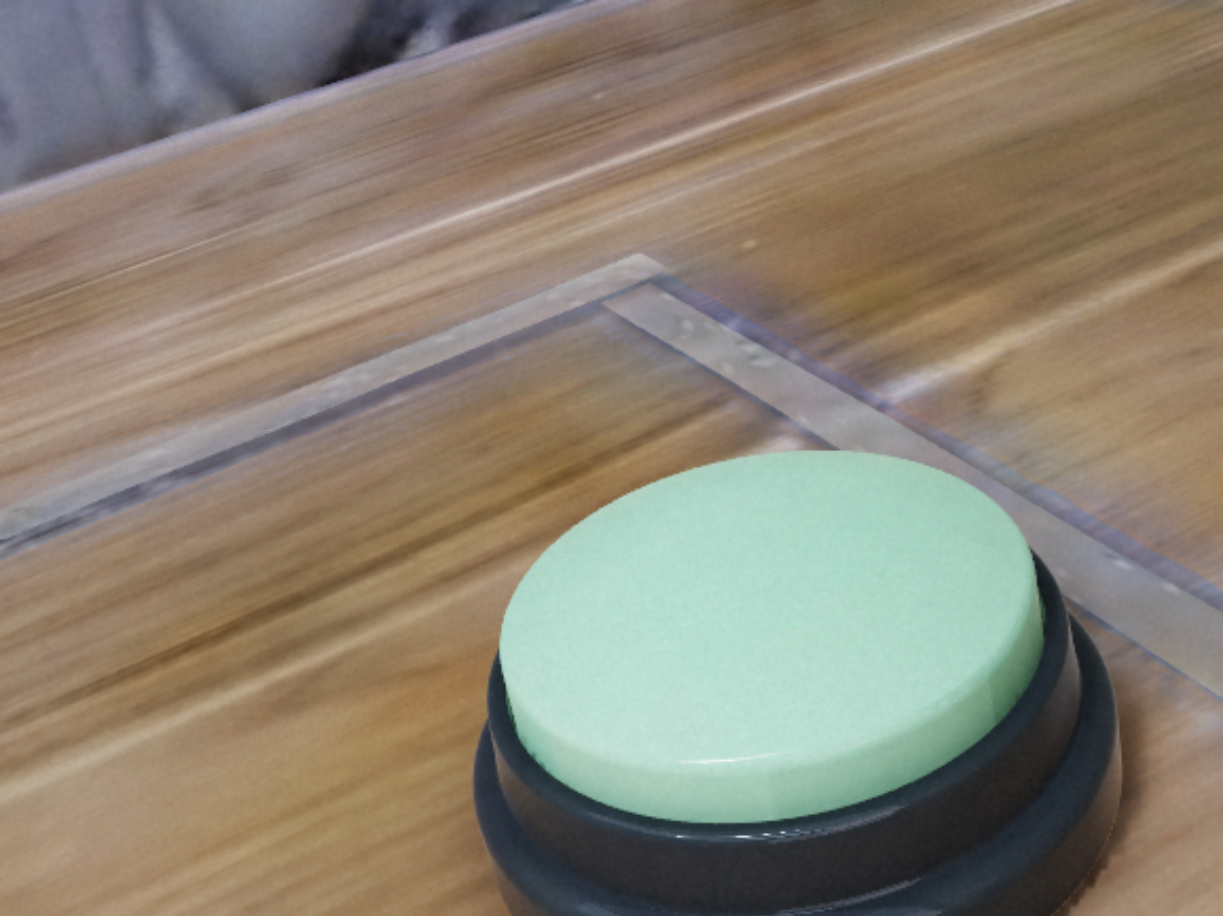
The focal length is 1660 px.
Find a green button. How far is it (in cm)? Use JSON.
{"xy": [703, 735], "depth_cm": 18.9}
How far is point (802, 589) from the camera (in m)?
0.199
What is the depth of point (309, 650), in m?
0.284
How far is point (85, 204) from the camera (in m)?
0.526
